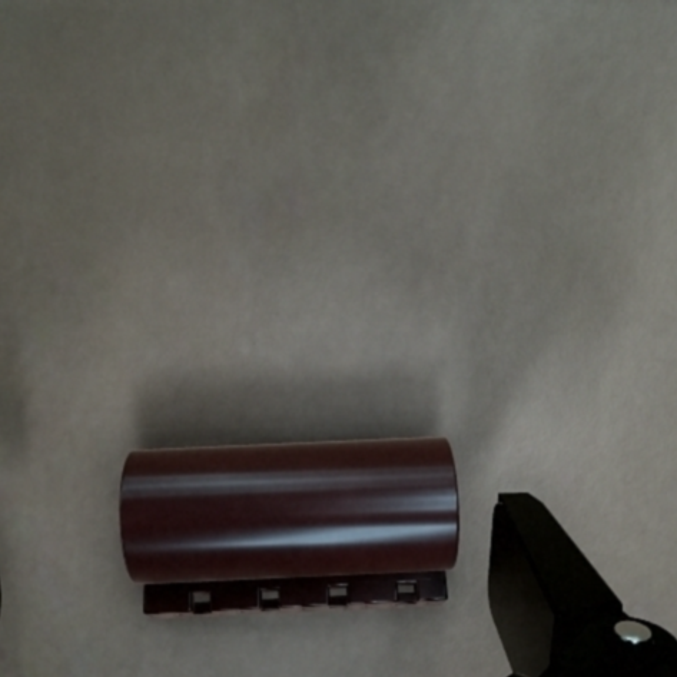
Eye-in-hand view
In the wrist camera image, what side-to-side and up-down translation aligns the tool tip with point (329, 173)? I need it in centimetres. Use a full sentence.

Getting the TCP in line with point (329, 173) takes 1.6 centimeters right and 6.2 centimeters up.

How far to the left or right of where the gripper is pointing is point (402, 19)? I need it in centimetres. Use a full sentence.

The sideways correction needed to align the end effector with point (402, 19) is 2.9 centimeters right.

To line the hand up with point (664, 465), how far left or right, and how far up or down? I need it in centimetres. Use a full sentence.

The planar move that aligns the end effector with point (664, 465) is 8.7 centimeters right and 0.2 centimeters up.

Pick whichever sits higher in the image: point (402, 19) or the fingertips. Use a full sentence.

Point (402, 19) is higher in the image.

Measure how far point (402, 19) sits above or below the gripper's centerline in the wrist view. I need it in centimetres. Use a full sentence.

In the wrist view, the vertical jog that puts the tool tip in line with point (402, 19) is 8.8 centimeters up.

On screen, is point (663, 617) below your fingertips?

Yes.

